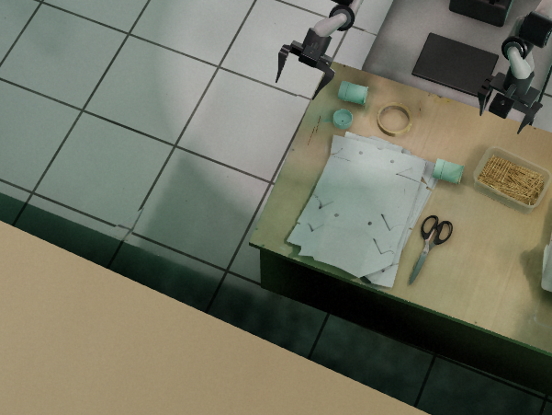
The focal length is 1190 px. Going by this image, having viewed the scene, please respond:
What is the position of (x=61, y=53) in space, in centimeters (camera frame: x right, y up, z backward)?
(-62.2, 44.6, -346.2)

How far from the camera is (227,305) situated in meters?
3.086

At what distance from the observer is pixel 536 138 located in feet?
9.815

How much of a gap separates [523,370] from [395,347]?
1.080 ft

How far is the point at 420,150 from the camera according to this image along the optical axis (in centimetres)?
297.4

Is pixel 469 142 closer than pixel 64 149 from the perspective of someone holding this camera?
Yes

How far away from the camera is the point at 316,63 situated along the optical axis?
260.8 cm

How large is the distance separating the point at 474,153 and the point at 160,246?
859 millimetres

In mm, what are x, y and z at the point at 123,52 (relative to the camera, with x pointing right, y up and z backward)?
(-444, 449, -3464)

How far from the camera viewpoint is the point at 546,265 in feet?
9.043

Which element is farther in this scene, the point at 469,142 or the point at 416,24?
the point at 416,24

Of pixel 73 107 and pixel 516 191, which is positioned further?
pixel 73 107

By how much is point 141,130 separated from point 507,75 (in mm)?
1164

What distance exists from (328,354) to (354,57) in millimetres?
922

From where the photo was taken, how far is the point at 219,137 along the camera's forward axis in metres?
3.327

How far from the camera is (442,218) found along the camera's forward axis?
2883 millimetres

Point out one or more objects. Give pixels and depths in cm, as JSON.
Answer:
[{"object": "flattened white box", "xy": [384, 279], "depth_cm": 280.0}, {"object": "clear toothpick container", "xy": [493, 150], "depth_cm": 292.3}, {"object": "black handled scissors", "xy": [426, 249], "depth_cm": 283.6}, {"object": "light turquoise holder", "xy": [345, 88], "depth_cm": 300.6}]

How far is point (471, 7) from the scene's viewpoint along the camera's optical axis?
3247mm
